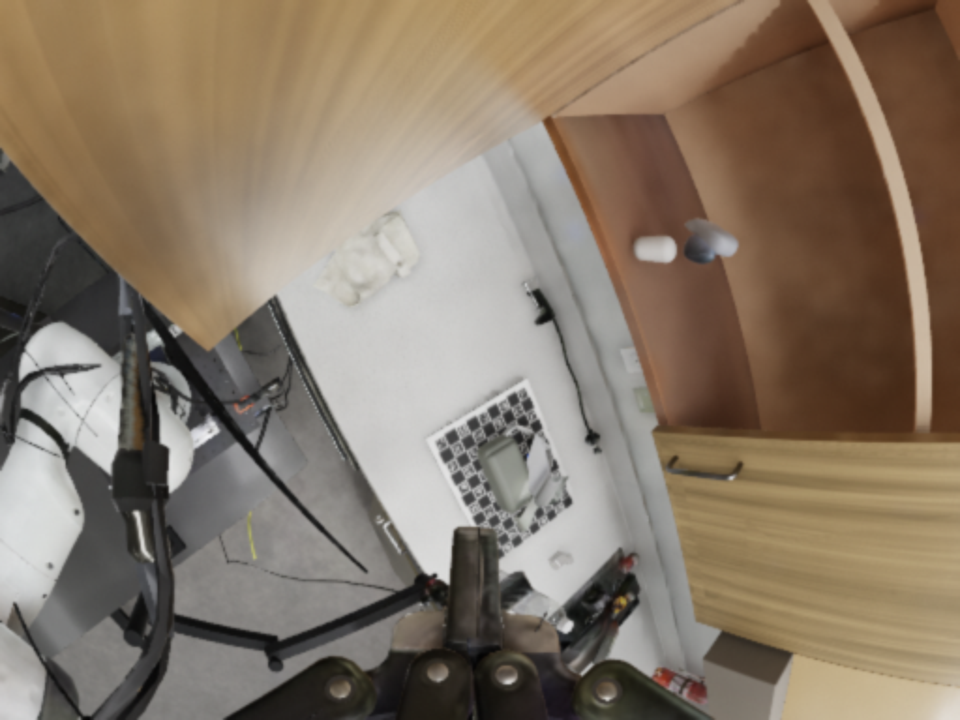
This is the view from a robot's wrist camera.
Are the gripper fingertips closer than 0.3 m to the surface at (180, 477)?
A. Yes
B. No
B. No
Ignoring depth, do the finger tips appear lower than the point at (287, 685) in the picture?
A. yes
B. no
B. no
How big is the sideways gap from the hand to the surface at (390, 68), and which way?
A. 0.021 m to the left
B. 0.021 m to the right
A. 0.021 m to the left
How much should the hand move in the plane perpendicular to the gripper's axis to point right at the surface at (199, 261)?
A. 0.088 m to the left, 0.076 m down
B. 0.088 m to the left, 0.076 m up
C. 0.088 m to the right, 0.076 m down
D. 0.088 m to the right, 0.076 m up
B. 0.088 m to the left, 0.076 m up
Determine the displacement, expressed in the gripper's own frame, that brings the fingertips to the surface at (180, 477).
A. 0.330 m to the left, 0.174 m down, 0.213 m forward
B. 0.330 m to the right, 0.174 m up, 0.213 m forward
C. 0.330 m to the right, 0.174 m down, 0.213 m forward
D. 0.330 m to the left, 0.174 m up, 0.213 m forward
A. 0.330 m to the left, 0.174 m down, 0.213 m forward
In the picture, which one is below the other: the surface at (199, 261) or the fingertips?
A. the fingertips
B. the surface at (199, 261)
A. the fingertips
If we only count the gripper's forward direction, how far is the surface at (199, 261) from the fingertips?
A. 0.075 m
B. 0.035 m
B. 0.035 m
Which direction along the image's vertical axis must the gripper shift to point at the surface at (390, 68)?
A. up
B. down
A. up
